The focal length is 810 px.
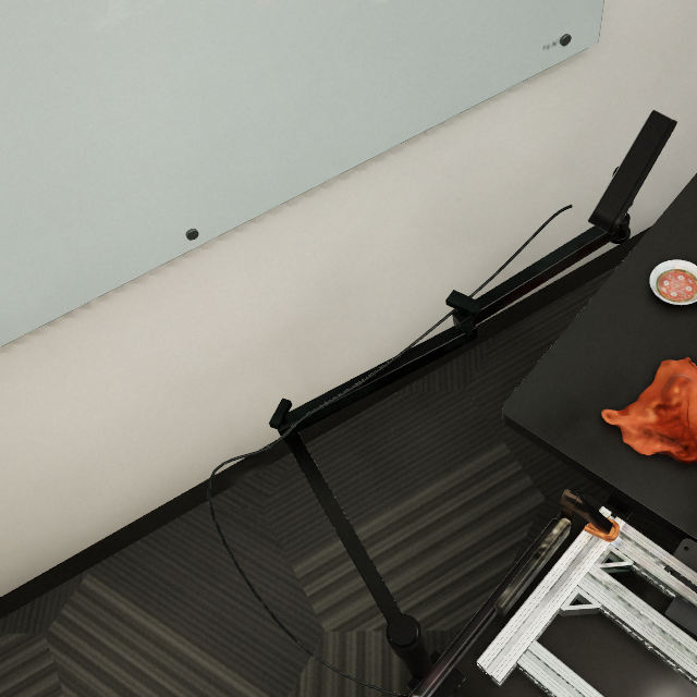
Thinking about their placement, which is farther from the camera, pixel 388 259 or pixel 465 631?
pixel 388 259

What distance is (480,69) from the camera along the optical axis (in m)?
1.417

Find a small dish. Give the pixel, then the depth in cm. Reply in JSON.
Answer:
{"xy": [669, 289], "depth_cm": 128.8}

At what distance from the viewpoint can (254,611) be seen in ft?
6.479

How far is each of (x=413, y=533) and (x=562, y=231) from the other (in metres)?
0.834

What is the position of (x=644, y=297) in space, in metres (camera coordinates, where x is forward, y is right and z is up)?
(1.293, 0.471, 0.081)

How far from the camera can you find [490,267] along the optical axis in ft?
6.482

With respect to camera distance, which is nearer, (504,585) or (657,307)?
(504,585)

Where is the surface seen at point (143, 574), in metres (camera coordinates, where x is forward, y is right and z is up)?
(2.071, -0.524, -0.577)

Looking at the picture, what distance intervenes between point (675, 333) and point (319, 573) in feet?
3.620

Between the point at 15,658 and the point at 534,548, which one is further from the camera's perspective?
the point at 15,658

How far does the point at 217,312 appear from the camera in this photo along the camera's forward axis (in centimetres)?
160.0

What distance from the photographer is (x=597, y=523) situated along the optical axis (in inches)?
42.73

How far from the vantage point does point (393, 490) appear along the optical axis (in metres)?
2.072

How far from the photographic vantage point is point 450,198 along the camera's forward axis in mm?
1697

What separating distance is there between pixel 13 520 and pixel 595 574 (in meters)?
1.278

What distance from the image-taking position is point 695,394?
1154 millimetres

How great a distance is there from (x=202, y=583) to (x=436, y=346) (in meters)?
1.232
